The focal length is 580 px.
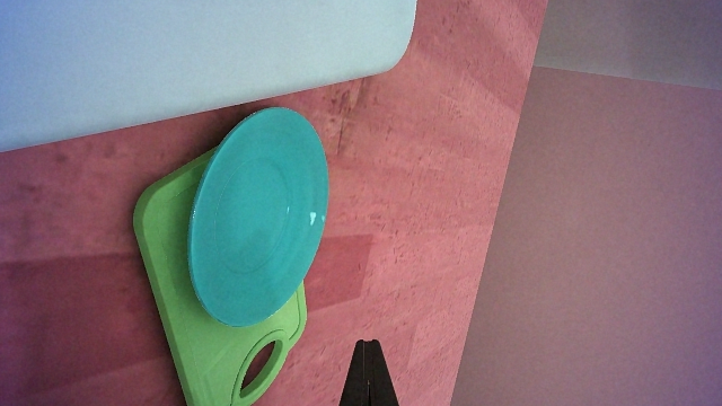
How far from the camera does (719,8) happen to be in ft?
5.229

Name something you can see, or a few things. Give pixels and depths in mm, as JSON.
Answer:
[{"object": "blue plate", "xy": [244, 261], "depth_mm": 260}]

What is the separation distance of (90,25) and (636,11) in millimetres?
1997

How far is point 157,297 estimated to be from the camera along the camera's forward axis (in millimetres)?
224

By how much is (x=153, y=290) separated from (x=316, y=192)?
100 mm

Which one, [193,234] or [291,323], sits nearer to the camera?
[193,234]

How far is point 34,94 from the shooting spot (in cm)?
6.1

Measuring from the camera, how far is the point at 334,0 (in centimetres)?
10.7

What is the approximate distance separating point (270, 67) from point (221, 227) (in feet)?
0.511

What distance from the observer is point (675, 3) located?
5.356 feet

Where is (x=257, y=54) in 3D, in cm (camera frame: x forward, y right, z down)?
(9.2, -1.6, -2.4)

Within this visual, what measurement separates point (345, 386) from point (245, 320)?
0.130 m

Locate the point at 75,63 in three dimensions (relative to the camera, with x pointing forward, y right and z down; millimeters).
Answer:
(64, -32, -16)

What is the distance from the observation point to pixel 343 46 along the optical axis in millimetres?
114

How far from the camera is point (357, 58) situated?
0.393 ft

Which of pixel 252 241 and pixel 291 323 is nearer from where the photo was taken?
pixel 252 241

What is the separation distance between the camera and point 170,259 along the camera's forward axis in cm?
22.2

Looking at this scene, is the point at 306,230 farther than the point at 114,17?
Yes
